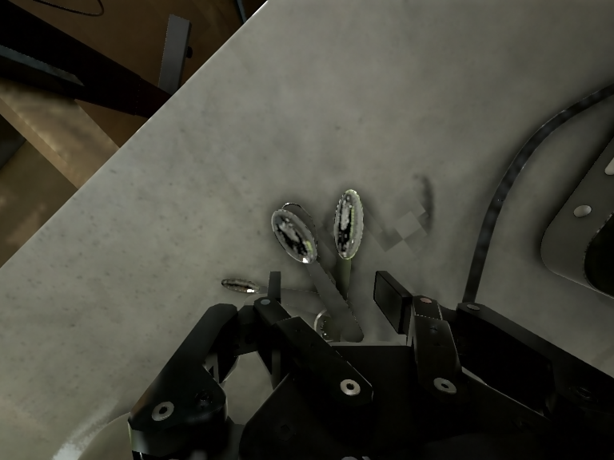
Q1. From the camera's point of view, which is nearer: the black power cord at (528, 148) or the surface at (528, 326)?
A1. The black power cord at (528, 148)

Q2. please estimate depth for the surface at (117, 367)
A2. 0.21m

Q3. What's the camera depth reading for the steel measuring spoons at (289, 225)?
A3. 0.18m

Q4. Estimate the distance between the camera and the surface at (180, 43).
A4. 0.84m

